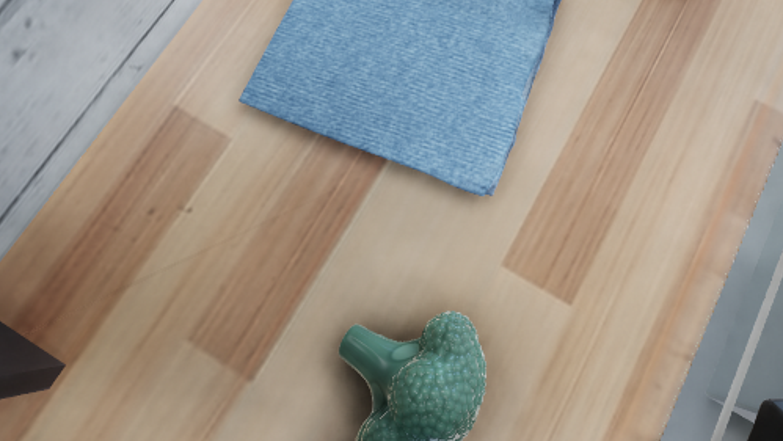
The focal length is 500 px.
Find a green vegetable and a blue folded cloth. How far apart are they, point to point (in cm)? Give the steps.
Green vegetable: pixel (413, 374), depth ≈ 15.6 cm
Blue folded cloth: pixel (427, 24), depth ≈ 21.2 cm
Difference across the image ≈ 12.6 cm
Depth difference = 21.2 - 15.6 = 5.6 cm
Straight-line distance = sqrt(difference across the image^2 + depth difference^2) = sqrt(12.6^2 + 5.6^2) = 13.8 cm
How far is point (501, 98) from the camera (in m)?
0.205
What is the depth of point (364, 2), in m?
0.214
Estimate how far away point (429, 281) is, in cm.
19.2
